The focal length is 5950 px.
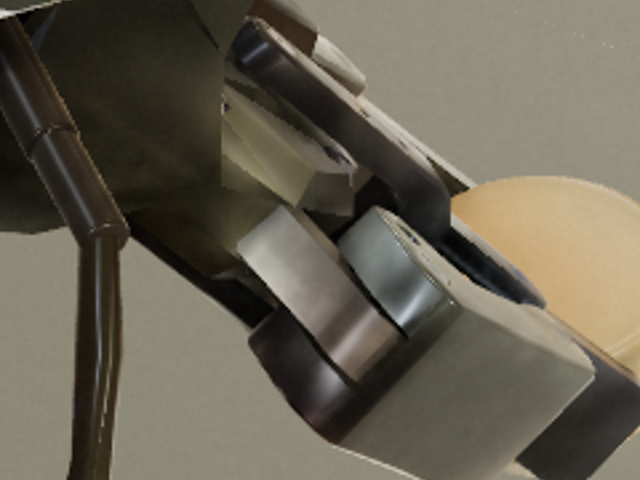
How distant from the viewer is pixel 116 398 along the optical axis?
0.751 m

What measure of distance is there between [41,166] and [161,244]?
0.085m

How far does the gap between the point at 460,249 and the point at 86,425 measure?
124 millimetres

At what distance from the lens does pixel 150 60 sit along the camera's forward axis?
0.801m

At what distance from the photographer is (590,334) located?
90.7 cm

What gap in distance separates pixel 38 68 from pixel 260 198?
5.8 cm

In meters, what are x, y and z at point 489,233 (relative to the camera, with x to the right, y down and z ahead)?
(0.026, -0.001, 0.924)

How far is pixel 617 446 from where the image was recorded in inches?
35.71

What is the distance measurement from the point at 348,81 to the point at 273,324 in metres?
0.091

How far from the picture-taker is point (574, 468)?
905 mm

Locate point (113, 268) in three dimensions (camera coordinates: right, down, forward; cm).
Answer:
(-2.6, 0.4, 75.2)

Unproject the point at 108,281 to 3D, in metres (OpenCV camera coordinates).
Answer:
(-0.027, 0.005, 0.751)

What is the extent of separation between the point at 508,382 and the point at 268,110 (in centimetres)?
5.1

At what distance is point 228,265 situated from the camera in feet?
2.700

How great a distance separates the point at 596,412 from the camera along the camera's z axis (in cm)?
90.0

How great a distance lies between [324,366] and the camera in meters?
0.812

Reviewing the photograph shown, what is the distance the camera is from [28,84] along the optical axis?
77.0cm

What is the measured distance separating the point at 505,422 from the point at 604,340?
0.209 ft
